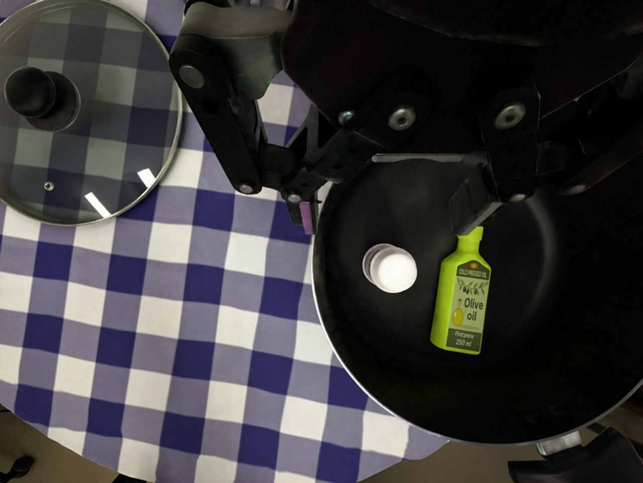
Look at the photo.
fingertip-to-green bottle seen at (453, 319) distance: 14.9 cm.
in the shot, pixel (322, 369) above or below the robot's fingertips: Below.
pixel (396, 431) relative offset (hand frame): Right by 3.8 cm; down by 13.9 cm; forward by 20.1 cm.
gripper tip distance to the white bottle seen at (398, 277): 7.1 cm.
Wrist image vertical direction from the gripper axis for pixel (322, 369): Down.
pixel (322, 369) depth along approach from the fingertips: 17.7 cm.
